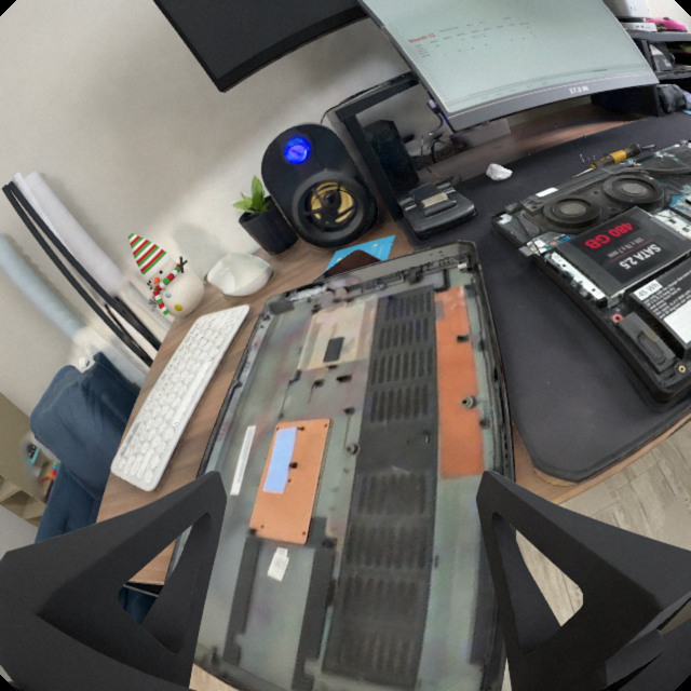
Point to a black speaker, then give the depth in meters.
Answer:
(326,218), 0.426 meters

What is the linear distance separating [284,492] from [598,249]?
28.9cm

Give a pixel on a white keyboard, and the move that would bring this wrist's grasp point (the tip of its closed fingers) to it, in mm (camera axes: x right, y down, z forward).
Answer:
(148, 441), offset (-242, 69, 239)

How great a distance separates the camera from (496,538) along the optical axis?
0.269 ft

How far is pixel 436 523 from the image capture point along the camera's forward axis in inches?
6.09

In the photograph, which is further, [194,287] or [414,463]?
[194,287]

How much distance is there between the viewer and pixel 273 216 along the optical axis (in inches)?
20.54

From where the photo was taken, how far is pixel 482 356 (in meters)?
0.208

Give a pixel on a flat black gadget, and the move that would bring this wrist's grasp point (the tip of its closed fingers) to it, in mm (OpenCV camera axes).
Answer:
(435, 217), offset (99, -191, 239)

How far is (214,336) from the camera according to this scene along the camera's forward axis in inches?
17.11

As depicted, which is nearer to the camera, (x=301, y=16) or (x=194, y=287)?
(x=301, y=16)

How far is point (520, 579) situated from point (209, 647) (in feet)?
0.719

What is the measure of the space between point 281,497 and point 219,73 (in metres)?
0.507

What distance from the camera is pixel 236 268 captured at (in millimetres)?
481

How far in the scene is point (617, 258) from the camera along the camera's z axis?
17.1 centimetres

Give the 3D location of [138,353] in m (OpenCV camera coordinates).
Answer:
(-0.502, 0.020, 0.690)

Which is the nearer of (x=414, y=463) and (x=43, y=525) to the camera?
(x=414, y=463)

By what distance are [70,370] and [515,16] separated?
1.221 m

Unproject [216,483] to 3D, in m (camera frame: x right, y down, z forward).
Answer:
(-0.043, 0.045, 0.096)

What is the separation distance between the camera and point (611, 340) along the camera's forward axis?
0.510ft
